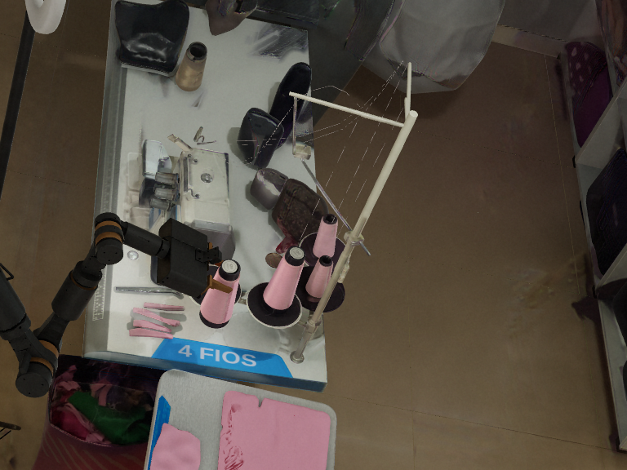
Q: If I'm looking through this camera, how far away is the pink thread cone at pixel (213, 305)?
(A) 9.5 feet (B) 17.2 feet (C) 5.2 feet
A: A
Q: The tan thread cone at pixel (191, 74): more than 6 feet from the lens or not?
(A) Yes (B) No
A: A
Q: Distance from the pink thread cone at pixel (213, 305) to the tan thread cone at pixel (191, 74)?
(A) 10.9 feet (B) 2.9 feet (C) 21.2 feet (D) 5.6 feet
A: B
